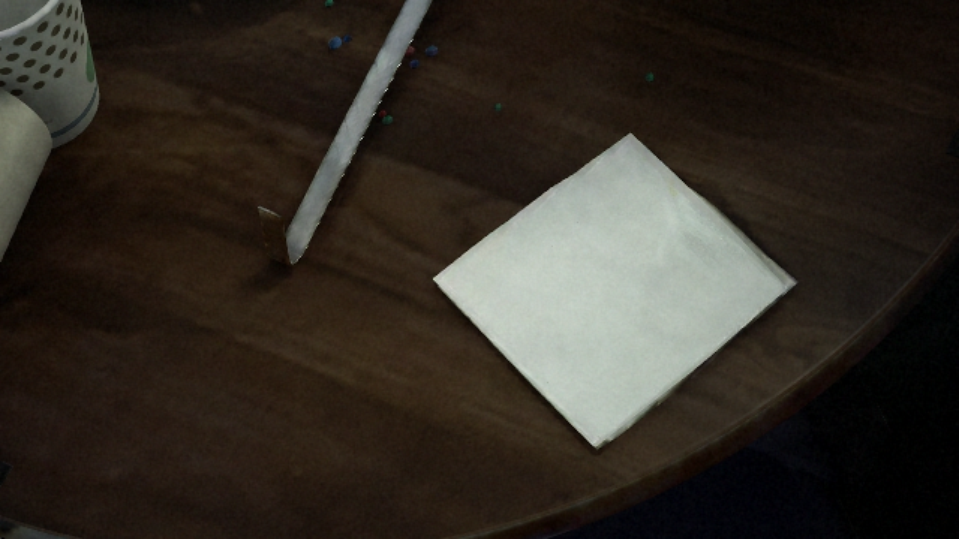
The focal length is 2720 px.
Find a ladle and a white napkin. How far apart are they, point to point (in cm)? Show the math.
Ladle: pixel (384, 74), depth ≈ 133.0 cm
White napkin: pixel (544, 286), depth ≈ 128.8 cm
Gap across the image ≈ 12.9 cm
Depth gap = 133.0 − 128.8 = 4.2 cm
Distance = √(gap across the image² + depth gap²) = √(12.9² + 4.2²) = 13.6 cm
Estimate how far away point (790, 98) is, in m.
1.330
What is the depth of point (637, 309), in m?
1.273
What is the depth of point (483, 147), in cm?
133.7
